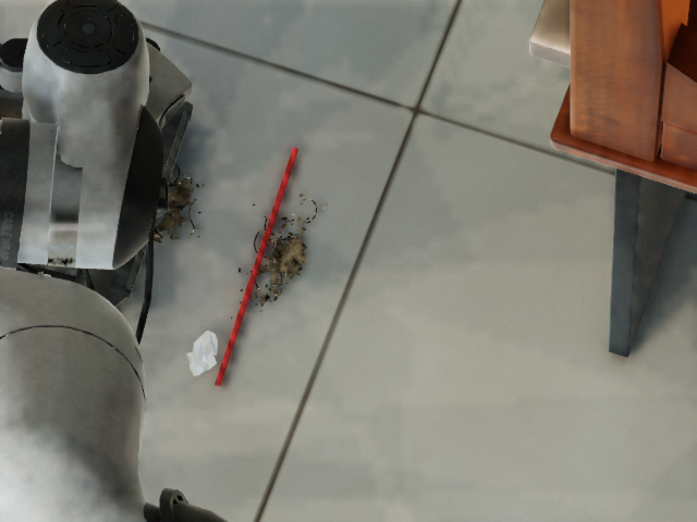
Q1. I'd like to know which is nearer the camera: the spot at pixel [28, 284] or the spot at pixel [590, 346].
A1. the spot at pixel [28, 284]

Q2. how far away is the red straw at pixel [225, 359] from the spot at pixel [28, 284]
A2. about 56 cm

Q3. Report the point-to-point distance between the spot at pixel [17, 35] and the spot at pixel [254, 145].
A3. about 23 cm

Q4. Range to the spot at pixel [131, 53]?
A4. about 173 cm

